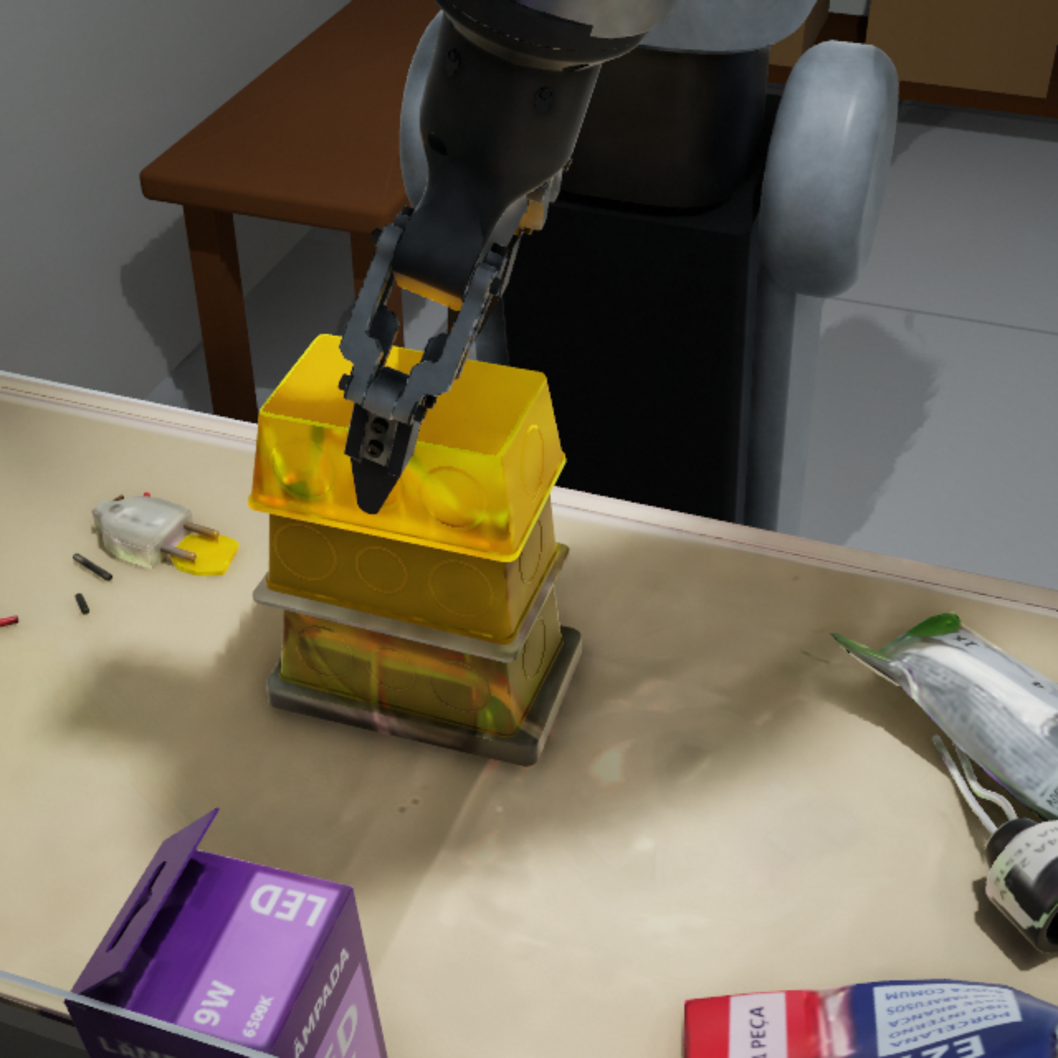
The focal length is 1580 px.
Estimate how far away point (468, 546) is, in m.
0.564
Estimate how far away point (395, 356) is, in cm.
59.2
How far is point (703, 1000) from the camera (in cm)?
52.8
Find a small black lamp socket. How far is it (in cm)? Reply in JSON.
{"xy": [1029, 870], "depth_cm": 53.4}
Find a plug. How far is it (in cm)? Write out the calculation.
Position in the image: (142, 519)
Endpoints: (92, 512), (232, 559)
Apparent size = √((232 − 92)² + (559 − 512)²) = 148 px
Actual size ≈ 7.1 cm
Distance from the camera = focal length × actual size / apparent size = 1580 × 7.1 / 148 = 75.8 cm
